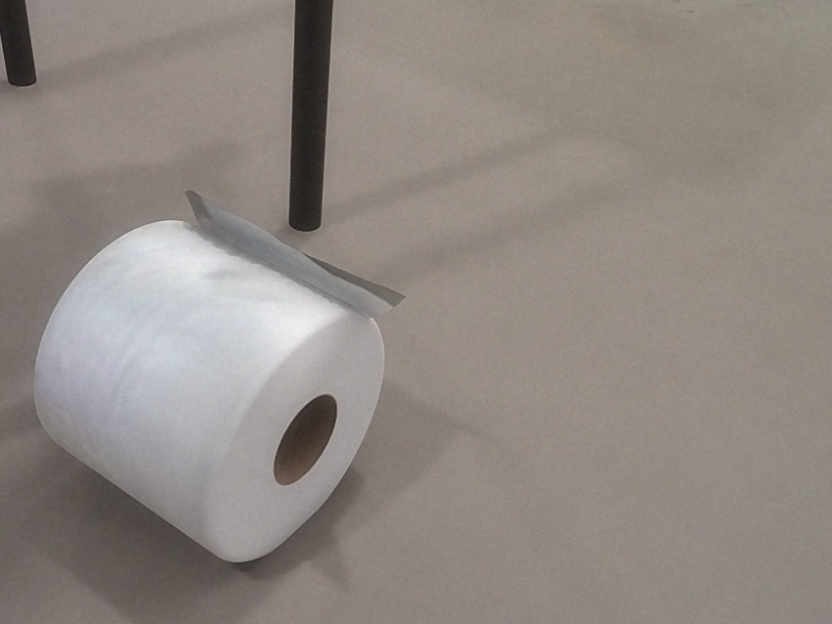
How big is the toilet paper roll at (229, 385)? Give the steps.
Physical size ~ 14.7 cm
Opposite edges: (59, 300), (357, 449)
Apparent size = sqrt((357 - 59)**2 + (449 - 300)**2) = 333 px
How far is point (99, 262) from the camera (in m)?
0.387
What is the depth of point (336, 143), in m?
0.728
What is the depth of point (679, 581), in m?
0.426
